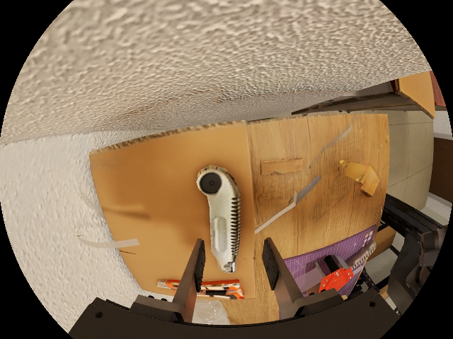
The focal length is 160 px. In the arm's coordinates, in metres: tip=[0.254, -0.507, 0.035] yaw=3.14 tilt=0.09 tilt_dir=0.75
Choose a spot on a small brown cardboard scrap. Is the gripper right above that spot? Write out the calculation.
Small brown cardboard scrap: at (266, 168)
Spot straight below the gripper: (234, 226)
Error right in the image ≈ 0.051 m
Error up in the image ≈ 0.047 m
Image right, in the arm's axes = (cos(yaw), sin(yaw)) = (cos(3.14), sin(3.14)) = (-1.000, 0.002)
Image up, in the arm's axes = (-sin(yaw), cos(yaw)) = (-0.002, -1.000)
Move = error right · image right + error up · image up = 0.051 · (-1.000, 0.002) + 0.047 · (-0.002, -1.000) = (-0.051, -0.047) m
Goal = tip + move = (0.254, -0.507) + (-0.051, -0.047) = (0.203, -0.554) m
Length of the move = √((-0.051)² + (-0.047)²) = 0.069 m
Lined up (within 0.02 m)? 0.069 ≥ 0.02, so no
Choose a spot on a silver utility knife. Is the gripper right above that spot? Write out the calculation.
Silver utility knife: at (224, 209)
Spot straight below the gripper: (234, 226)
Error right in the image ≈ -0.013 m
Error up in the image ≈ 0.023 m
Image right, in the arm's axes = (cos(yaw), sin(yaw)) = (cos(3.14), sin(3.14)) = (-1.000, 0.002)
Image up, in the arm's axes = (-sin(yaw), cos(yaw)) = (-0.002, -1.000)
Move = error right · image right + error up · image up = -0.013 · (-1.000, 0.002) + 0.023 · (-0.002, -1.000) = (0.013, -0.023) m
Goal = tip + move = (0.254, -0.507) + (0.013, -0.023) = (0.267, -0.530) m
Length of the move = √(0.013² + (-0.023)²) = 0.026 m
Lined up (within 0.02 m)? 0.026 ≥ 0.02, so no
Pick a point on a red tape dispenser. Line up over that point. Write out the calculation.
Red tape dispenser: at (315, 281)
Spot straight below the gripper: (234, 226)
Error right in the image ≈ 0.196 m
Error up in the image ≈ -0.215 m
Image right, in the arm's axes = (cos(yaw), sin(yaw)) = (cos(3.14), sin(3.14)) = (-1.000, 0.002)
Image up, in the arm's axes = (-sin(yaw), cos(yaw)) = (-0.002, -1.000)
Move = error right · image right + error up · image up = 0.196 · (-1.000, 0.002) + (-0.215) · (-0.002, -1.000) = (-0.196, 0.215) m
Goal = tip + move = (0.254, -0.507) + (-0.196, 0.215) = (0.058, -0.292) m
Length of the move = √((-0.196)² + 0.215²) = 0.291 m
Lined up before moving (within 0.02 m)? 0.291 ≥ 0.02, so no
